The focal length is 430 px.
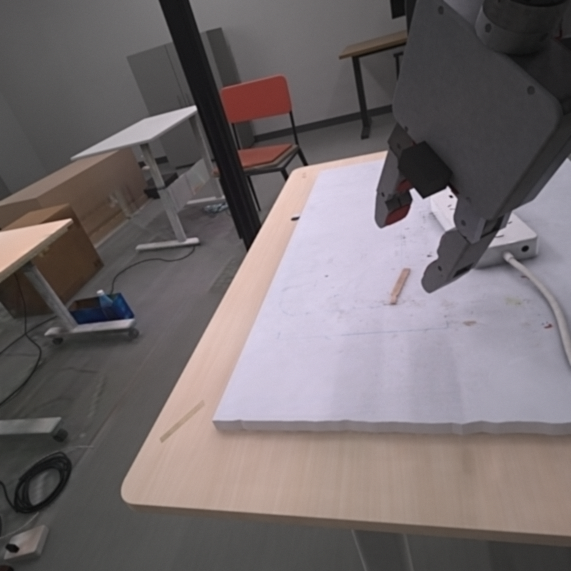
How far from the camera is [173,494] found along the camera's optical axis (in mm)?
426

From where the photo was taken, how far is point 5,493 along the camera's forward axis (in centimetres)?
146.0

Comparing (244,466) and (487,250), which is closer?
(244,466)

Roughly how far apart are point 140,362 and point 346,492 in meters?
1.688

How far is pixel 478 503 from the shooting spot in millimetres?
345

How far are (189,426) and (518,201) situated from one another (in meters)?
0.406

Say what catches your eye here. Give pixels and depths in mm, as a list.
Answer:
- white power strip cord (566, 344): 422 mm

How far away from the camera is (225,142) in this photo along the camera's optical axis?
196.8 centimetres

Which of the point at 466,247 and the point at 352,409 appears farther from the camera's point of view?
the point at 352,409

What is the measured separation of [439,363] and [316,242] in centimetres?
36.8

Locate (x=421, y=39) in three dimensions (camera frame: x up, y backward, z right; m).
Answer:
(0.184, -0.321, 0.102)

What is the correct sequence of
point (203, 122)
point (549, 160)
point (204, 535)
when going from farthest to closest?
1. point (203, 122)
2. point (204, 535)
3. point (549, 160)

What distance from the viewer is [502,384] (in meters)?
0.415

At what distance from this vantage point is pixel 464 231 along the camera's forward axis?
37.6 centimetres

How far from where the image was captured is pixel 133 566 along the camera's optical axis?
1138 millimetres

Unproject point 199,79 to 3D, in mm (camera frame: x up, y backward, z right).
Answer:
(882, -1834, -370)

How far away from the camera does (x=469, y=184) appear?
34.0 cm

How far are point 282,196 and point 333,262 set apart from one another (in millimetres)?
428
